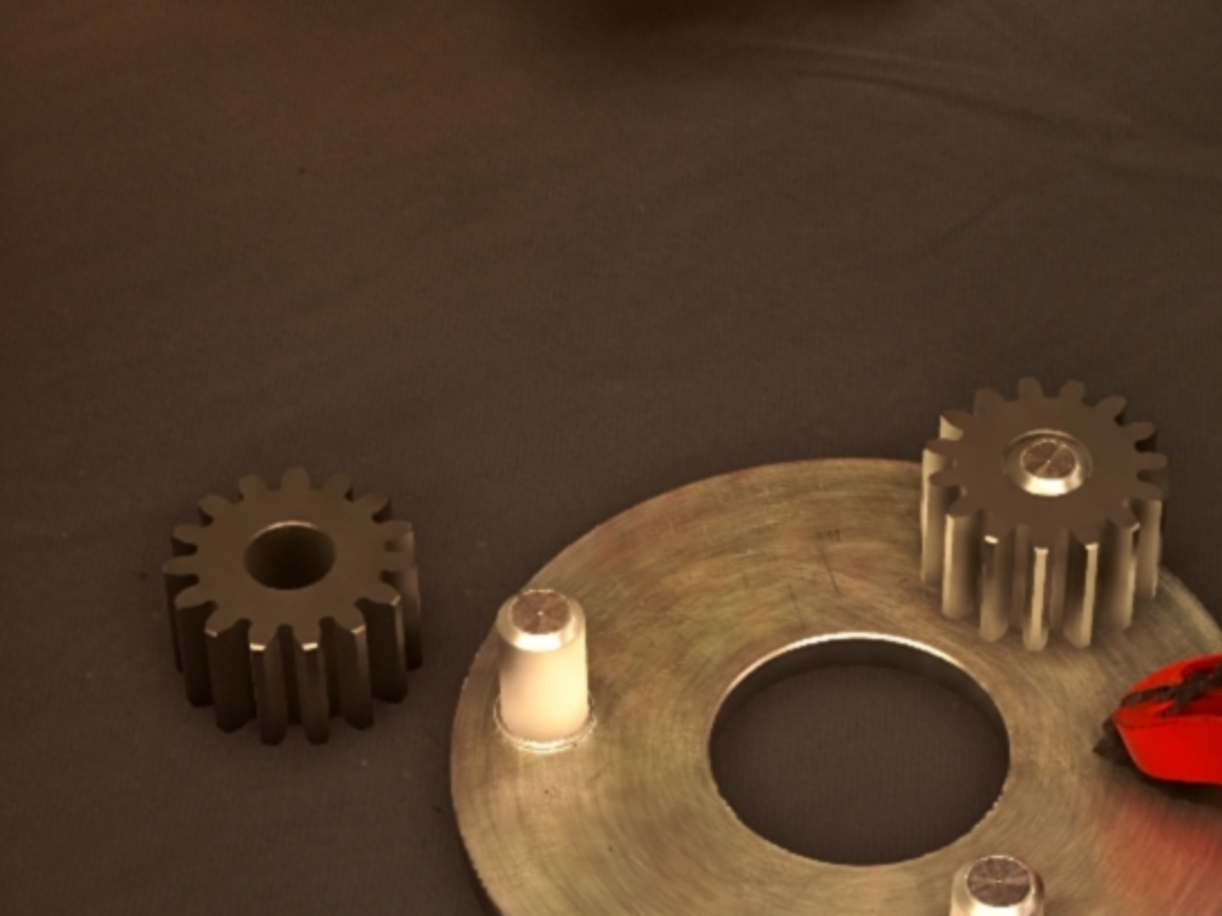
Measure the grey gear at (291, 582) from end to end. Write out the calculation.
Real span ≈ 4.5 cm
Opposite edges: (279, 489), (313, 746)
Span in the image = √((313 - 279)² + (746 - 489)²) = 259 px
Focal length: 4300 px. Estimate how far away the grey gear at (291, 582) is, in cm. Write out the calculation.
Depth = focal length × real span / span in the image = 4300 × 4.5 / 259 = 74.7 cm
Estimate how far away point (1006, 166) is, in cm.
84.1
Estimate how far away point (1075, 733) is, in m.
0.725
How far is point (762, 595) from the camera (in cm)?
74.7
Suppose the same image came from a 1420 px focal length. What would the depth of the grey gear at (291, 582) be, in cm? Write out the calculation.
Depth = focal length × real span / span in the image = 1420 × 4.5 / 259 = 24.7 cm
